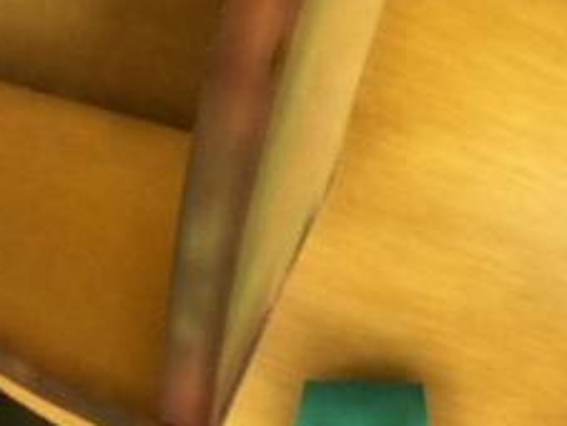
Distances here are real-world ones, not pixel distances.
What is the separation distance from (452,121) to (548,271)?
0.044m

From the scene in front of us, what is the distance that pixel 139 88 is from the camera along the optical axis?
0.320 ft

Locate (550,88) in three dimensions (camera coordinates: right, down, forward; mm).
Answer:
(57, -28, 82)

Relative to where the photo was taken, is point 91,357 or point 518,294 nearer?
point 91,357

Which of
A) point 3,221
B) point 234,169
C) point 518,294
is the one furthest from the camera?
point 518,294

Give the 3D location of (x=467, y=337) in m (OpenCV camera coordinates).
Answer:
(0.045, 0.032, 0.102)

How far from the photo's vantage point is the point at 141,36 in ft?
0.309

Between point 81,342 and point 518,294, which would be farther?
point 518,294

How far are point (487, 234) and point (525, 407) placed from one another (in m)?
0.057

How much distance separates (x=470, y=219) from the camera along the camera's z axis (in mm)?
94

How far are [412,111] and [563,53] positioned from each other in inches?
1.45

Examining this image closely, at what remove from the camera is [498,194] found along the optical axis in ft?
0.298

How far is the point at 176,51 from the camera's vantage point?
0.093 m

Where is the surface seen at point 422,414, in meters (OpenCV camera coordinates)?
(0.032, 0.049, 0.096)

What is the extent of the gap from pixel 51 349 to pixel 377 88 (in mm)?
81

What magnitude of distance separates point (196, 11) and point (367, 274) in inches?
2.81

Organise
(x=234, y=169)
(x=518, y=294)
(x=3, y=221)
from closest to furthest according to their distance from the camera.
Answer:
(x=234, y=169) → (x=3, y=221) → (x=518, y=294)

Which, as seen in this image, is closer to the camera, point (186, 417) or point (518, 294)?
point (186, 417)

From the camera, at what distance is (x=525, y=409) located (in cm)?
10.5

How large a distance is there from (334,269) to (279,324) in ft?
0.070

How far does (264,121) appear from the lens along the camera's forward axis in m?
0.018

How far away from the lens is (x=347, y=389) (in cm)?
10.9

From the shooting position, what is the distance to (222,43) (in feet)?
0.056
